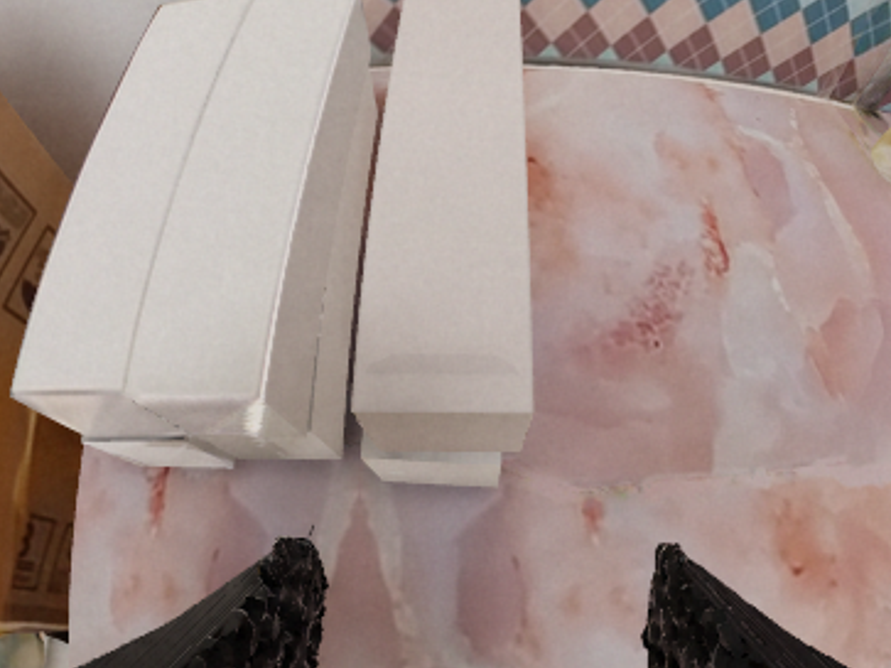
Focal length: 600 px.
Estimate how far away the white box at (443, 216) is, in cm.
15.4
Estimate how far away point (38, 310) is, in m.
0.134
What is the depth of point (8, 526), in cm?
24.0
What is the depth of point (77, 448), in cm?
29.4
